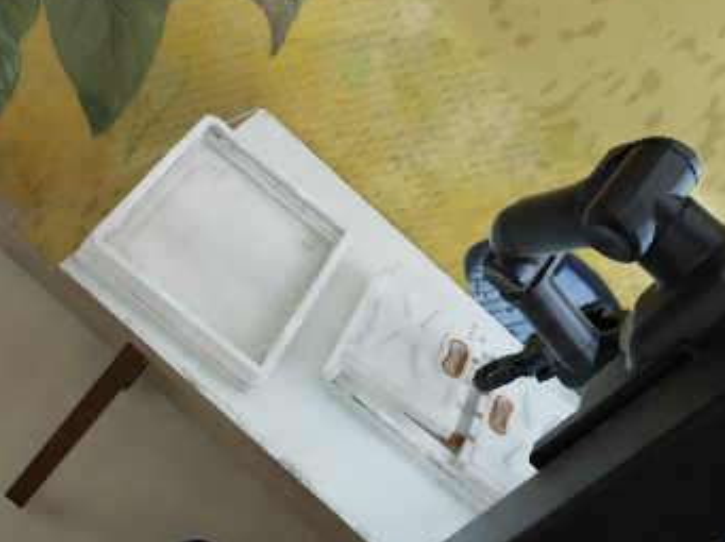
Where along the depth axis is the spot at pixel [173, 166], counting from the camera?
Looks like 2.08 metres.
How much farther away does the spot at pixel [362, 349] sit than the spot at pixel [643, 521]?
Roughly 0.63 metres farther from the camera.
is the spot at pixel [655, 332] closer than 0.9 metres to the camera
no
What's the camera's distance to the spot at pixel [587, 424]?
1.50 metres.
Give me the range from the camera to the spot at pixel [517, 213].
It's about 1.65 metres away.
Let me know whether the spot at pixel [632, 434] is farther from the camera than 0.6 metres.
yes
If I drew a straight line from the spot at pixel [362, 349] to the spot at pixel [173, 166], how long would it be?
Roughly 0.46 metres in a straight line.
